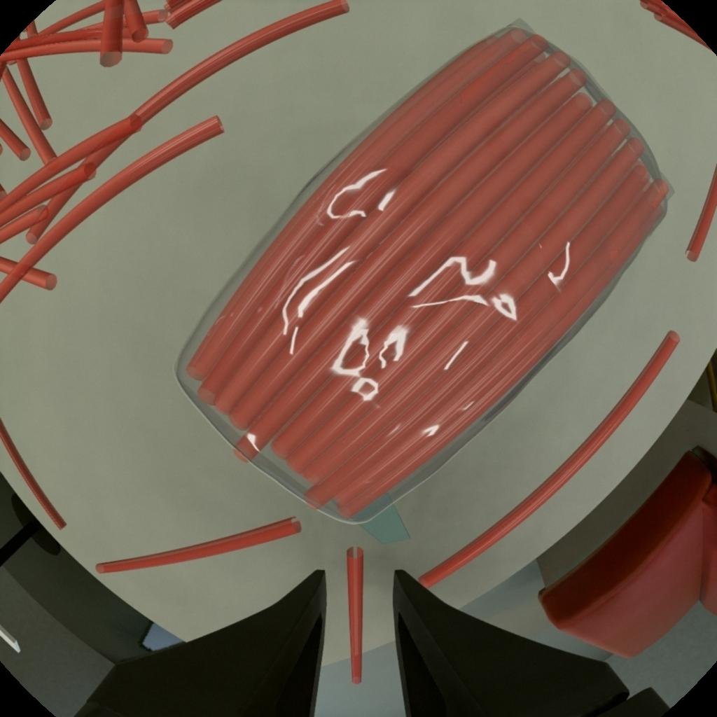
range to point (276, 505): 8.9 cm
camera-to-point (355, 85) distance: 6.2 cm
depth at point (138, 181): 6.7 cm
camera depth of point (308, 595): 6.2 cm
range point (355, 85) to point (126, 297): 8.4 cm
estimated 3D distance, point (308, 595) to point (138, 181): 11.7 cm
